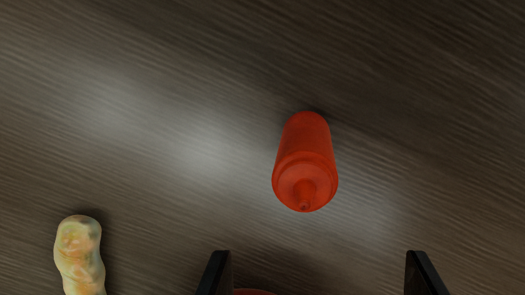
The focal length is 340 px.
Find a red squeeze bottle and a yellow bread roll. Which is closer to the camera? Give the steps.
Red squeeze bottle: pixel (312, 176), depth: about 16.8 cm
Yellow bread roll: pixel (69, 244), depth: about 25.7 cm
Depths: 16.8 < 25.7
Answer: red squeeze bottle
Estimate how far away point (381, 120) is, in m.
0.25
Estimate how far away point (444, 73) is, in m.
0.24
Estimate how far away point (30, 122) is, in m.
0.25
